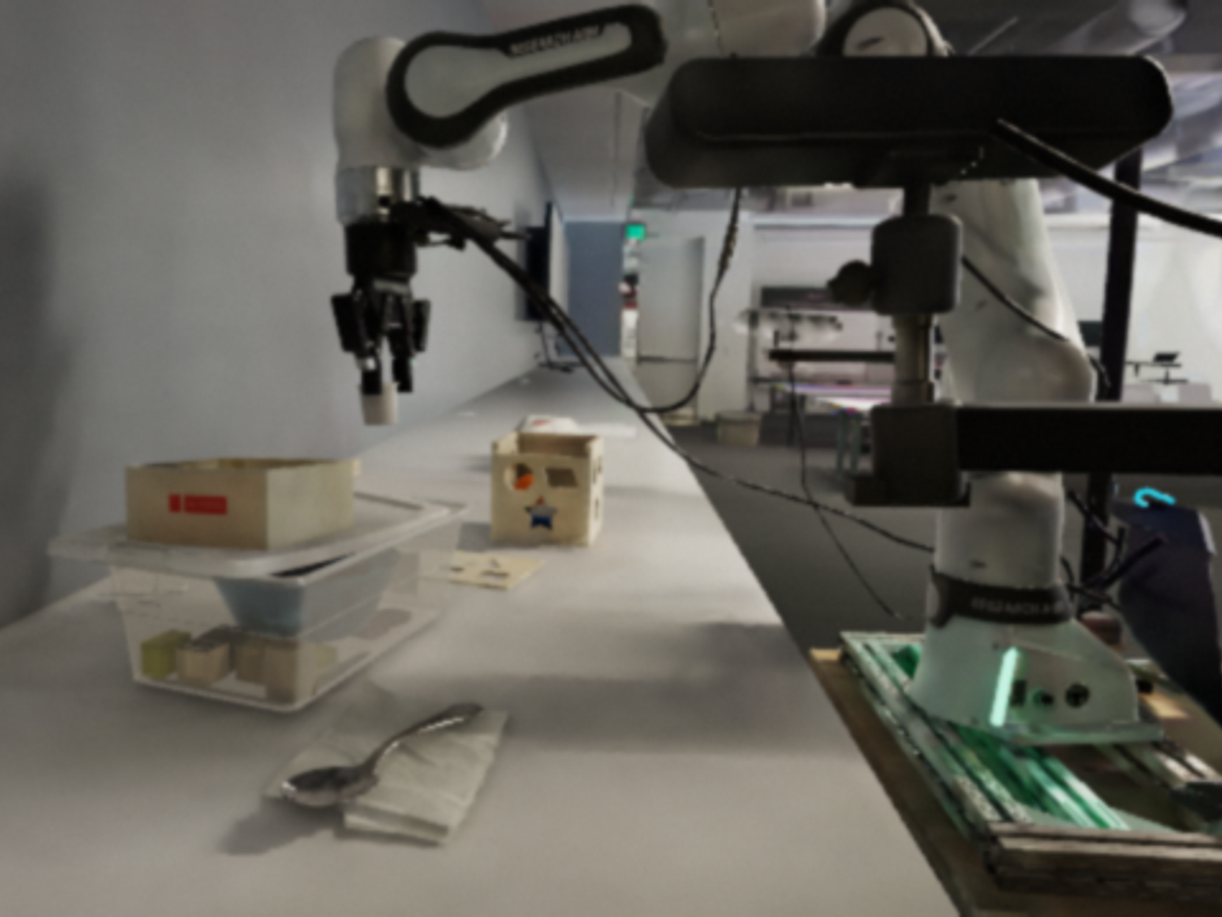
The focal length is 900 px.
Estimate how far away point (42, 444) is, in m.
0.93
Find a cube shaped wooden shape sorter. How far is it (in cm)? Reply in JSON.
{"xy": [568, 475], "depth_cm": 137.3}
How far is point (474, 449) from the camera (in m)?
2.25
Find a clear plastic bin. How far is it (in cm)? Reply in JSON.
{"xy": [281, 671], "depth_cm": 68.5}
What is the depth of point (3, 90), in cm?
84.9
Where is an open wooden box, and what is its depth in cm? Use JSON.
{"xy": [230, 503], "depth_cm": 68.5}
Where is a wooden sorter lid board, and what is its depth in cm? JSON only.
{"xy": [505, 566], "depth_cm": 112.3}
